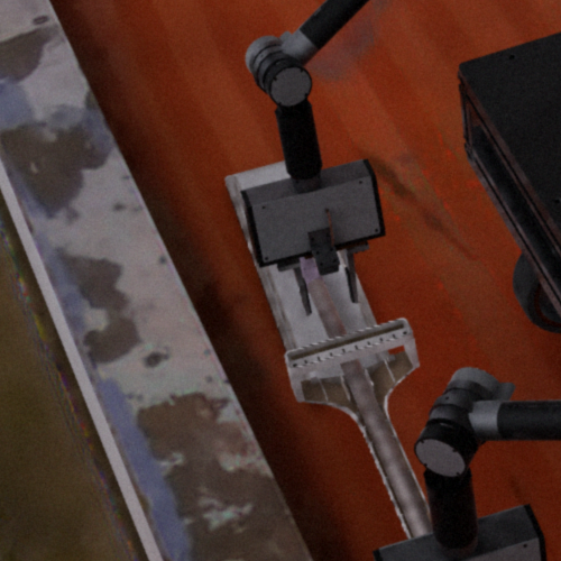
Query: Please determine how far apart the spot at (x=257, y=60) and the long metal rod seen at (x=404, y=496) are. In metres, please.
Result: 0.52
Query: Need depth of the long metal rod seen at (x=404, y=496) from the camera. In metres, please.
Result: 2.33
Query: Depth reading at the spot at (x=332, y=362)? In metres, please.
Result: 2.48
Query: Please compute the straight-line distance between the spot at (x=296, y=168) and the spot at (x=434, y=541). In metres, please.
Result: 0.61
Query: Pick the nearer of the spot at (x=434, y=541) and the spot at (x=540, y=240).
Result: spot at (x=434, y=541)
